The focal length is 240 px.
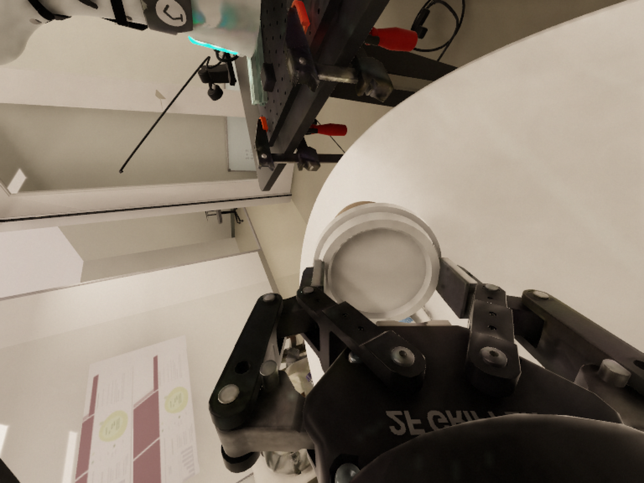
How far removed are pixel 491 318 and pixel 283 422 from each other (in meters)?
0.080

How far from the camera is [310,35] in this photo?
0.296m

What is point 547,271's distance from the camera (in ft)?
0.583

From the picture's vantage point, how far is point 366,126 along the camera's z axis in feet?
4.562

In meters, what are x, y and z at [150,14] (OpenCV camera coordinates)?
(-0.217, -0.288, 0.303)

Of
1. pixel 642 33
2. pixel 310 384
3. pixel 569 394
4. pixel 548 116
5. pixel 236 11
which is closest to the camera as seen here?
pixel 569 394

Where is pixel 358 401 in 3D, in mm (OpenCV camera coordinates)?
(10, 44, 66)

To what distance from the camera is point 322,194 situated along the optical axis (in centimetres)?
45.3

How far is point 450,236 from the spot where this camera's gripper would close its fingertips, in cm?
11.7

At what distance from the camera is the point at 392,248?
152mm

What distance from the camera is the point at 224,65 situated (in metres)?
0.686

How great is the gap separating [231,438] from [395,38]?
0.451 metres

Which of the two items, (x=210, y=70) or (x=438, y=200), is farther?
(x=210, y=70)

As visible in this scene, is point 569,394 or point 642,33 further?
point 642,33

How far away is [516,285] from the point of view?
19.6 cm

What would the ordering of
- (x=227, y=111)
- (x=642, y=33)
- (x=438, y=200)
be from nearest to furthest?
(x=642, y=33) → (x=438, y=200) → (x=227, y=111)

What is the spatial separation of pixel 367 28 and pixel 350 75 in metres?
0.048

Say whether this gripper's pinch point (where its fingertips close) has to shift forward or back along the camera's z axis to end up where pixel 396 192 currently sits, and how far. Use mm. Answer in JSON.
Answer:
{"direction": "forward", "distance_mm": 122}

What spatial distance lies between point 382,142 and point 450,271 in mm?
212

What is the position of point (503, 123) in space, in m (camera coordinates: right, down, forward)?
(0.141, -0.091, 0.185)

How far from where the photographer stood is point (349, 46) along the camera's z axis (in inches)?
10.37

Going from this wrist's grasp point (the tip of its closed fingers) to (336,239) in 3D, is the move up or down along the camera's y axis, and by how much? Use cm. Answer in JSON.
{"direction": "up", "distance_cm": 1.9}

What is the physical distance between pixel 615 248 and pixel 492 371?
0.160 meters

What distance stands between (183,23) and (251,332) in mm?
430

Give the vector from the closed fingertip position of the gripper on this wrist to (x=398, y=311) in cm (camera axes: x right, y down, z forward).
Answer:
(1.5, 3.1, -0.5)

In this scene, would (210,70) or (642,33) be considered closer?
(642,33)

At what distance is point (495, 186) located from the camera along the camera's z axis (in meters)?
0.197
